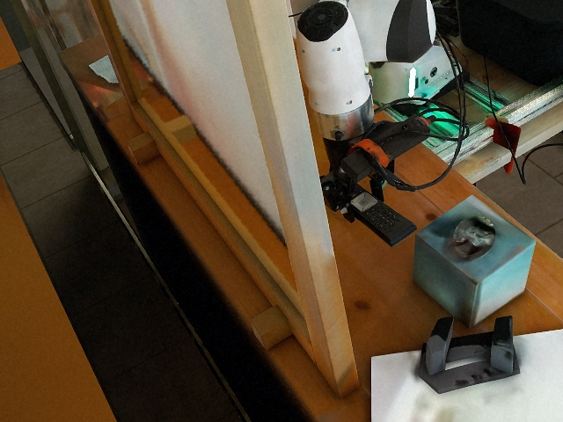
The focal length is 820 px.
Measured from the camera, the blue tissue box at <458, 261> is 1.22 meters away.
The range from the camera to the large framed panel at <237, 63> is 0.96 meters.
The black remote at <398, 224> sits 1.24 meters from the camera.
